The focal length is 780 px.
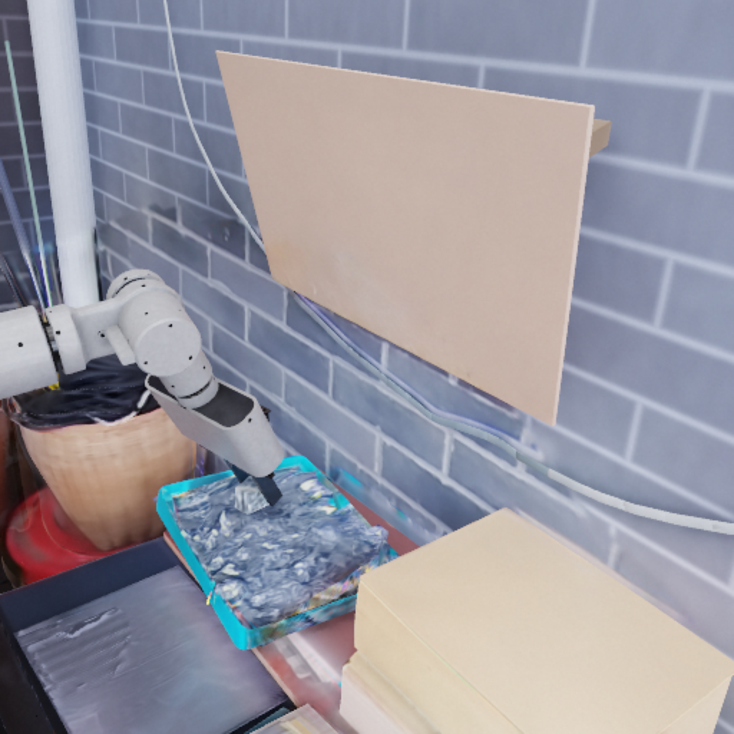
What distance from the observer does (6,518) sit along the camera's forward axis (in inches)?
56.85

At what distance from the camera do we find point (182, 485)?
103.5 centimetres

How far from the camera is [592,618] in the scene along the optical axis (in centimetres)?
67.3

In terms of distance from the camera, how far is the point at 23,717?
2.481ft

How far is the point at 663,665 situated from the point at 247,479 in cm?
51.8

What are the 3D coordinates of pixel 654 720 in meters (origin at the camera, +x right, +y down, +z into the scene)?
(0.213, 0.261, 0.578)

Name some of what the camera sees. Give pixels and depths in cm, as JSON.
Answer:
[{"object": "pale tan rectangular block", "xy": [588, 627], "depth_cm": 66.3}, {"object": "cable", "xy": [587, 491], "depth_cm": 74.2}, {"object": "cyan tray", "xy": [201, 571], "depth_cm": 88.9}]

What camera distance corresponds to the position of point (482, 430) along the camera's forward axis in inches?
33.13

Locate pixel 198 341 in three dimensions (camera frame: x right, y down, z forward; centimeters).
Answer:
(-14.9, -2.2, 69.1)

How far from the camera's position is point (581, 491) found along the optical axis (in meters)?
0.748

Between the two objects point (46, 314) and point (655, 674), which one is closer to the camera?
point (655, 674)

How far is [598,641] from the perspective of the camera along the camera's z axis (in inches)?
25.53

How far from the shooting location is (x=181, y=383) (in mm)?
794

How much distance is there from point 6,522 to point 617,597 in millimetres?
1166

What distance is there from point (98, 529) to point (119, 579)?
44.0cm

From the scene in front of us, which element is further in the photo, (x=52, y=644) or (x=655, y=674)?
(x=52, y=644)

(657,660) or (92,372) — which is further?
(92,372)

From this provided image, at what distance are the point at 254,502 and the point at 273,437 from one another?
14.1 cm
